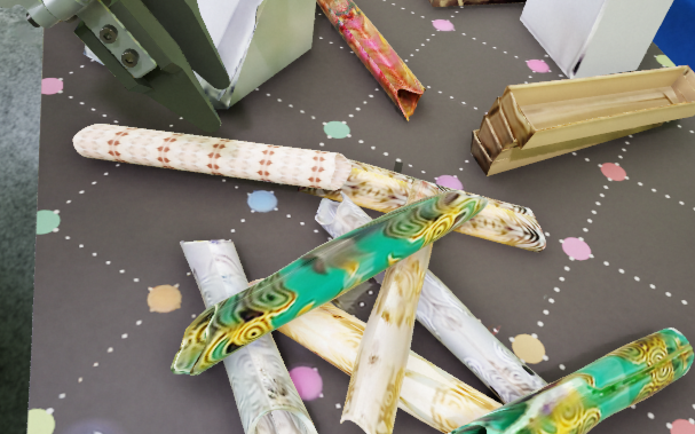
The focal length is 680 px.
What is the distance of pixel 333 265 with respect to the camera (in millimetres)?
248

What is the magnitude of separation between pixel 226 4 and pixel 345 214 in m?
0.12

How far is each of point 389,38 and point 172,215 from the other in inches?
7.84

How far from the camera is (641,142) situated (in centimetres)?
39.6

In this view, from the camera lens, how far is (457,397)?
9.73 inches

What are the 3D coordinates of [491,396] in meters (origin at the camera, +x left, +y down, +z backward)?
(-0.057, 0.071, -0.270)

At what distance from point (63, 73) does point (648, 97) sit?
0.32 m

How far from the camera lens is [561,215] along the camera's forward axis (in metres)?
0.34

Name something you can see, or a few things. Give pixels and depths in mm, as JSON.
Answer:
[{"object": "gold roll", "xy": [395, 333], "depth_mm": 239}, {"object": "cream roll", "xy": [266, 158], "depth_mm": 308}, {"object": "empty box", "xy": [647, 88], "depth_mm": 386}, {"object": "green roll", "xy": [610, 375], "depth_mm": 247}]

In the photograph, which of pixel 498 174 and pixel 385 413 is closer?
pixel 385 413

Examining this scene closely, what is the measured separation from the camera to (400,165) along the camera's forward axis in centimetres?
35.3

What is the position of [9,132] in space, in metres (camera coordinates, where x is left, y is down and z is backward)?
(0.343, -0.086, -0.684)

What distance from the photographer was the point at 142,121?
349 millimetres

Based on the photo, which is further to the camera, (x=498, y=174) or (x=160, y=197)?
(x=498, y=174)

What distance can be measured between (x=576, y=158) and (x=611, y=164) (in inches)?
0.80

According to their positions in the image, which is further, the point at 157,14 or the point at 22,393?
the point at 22,393

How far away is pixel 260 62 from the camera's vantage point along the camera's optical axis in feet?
1.18

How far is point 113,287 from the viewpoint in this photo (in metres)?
0.28
